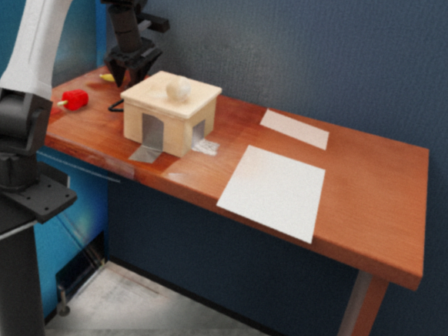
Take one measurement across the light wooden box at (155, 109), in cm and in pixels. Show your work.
True size ~ 20.3 cm
Endpoints: (123, 100), (213, 126)
Size in the image = sqrt((213 - 123)**2 + (126 - 100)**2) = 94 px
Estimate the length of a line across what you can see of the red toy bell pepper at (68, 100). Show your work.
True size ~ 7.3 cm
Endpoints: (57, 103), (88, 97)
Size in the image = sqrt((88 - 57)**2 + (103 - 97)**2) = 32 px
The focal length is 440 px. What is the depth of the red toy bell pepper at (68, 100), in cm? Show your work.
Depth = focal length * true size / size in the image = 440 * 7.3 / 32 = 100.4 cm
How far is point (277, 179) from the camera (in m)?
0.806
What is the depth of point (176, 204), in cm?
136.3
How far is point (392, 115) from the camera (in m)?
0.964
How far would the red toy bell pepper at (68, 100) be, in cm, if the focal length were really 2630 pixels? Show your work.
Depth = focal length * true size / size in the image = 2630 * 7.3 / 32 = 600.0 cm
